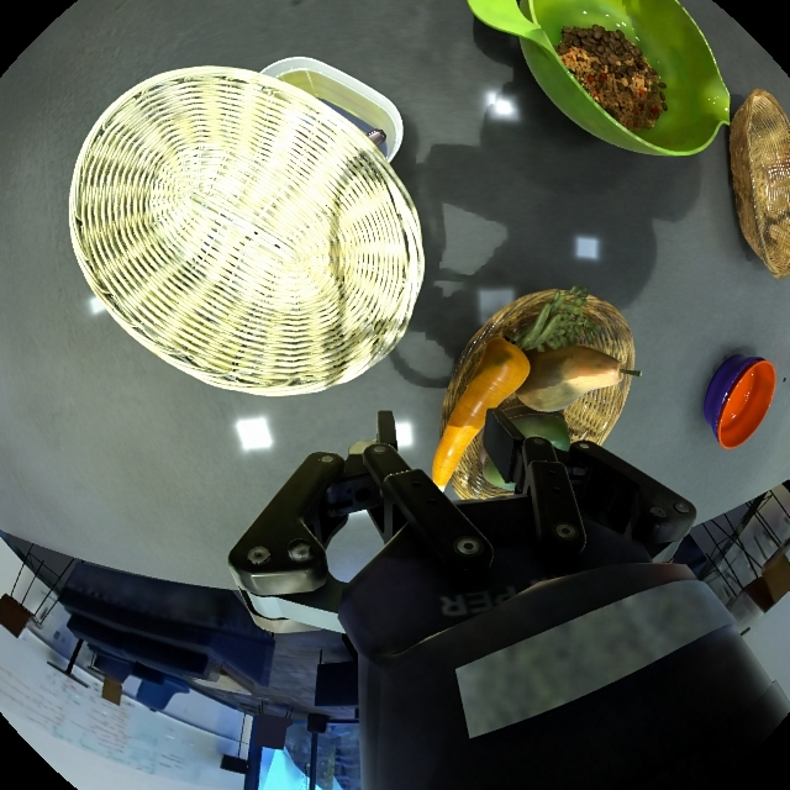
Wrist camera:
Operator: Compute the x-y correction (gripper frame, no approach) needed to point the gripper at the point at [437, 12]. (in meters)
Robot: The in-plane displacement from the gripper axis to the point at [437, 12] amounts to 0.023 m to the right and 0.321 m up.
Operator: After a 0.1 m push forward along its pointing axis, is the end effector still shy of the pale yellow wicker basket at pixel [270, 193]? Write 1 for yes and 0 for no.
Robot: 0
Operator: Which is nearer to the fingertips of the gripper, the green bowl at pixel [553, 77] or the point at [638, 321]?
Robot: The closer one is the green bowl at pixel [553, 77].
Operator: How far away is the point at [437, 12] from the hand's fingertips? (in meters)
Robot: 0.340 m in a straight line.
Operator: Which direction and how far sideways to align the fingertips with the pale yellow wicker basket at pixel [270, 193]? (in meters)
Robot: Best guess: 0.094 m to the left.
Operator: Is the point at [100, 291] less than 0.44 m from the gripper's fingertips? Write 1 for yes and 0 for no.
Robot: 1
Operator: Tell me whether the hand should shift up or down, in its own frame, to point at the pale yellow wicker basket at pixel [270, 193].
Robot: To aim directly at the pale yellow wicker basket at pixel [270, 193], the end effector must shift, in its own frame, up.
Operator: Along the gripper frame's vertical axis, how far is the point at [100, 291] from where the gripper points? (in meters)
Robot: For the arm to point straight at the point at [100, 291], its up/down shift in the tool frame is 0.080 m up.
